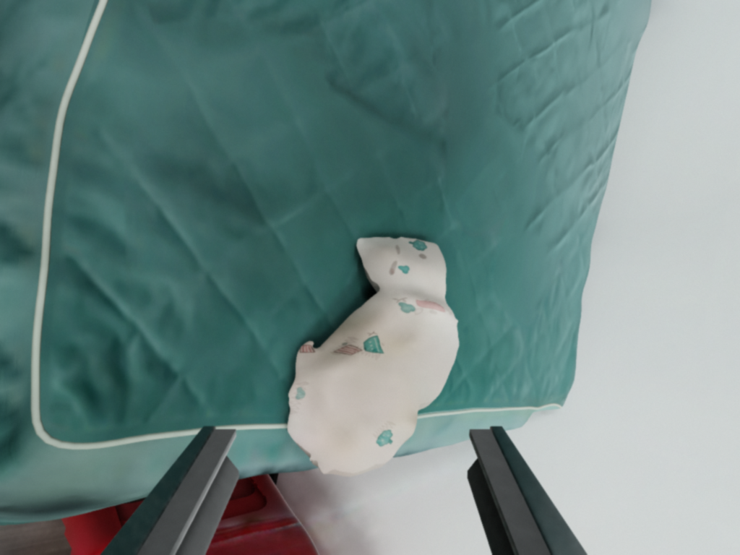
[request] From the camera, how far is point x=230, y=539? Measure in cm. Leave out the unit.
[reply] 73.9
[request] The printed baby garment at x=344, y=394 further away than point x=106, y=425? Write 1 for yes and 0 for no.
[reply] 1
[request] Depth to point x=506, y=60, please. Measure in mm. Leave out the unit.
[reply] 407
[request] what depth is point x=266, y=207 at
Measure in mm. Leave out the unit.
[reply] 284
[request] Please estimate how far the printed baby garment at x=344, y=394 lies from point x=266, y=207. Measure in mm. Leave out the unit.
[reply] 128
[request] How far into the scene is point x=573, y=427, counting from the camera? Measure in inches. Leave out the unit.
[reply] 23.9
